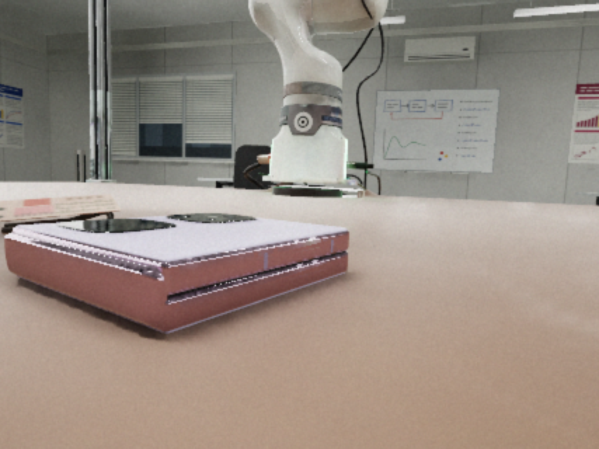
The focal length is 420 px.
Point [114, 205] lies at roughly twenty-two centimetres from the camera.
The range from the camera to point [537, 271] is seventeen centimetres.
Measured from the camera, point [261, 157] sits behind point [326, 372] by eighty-three centimetres.
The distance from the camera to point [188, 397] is six centimetres.
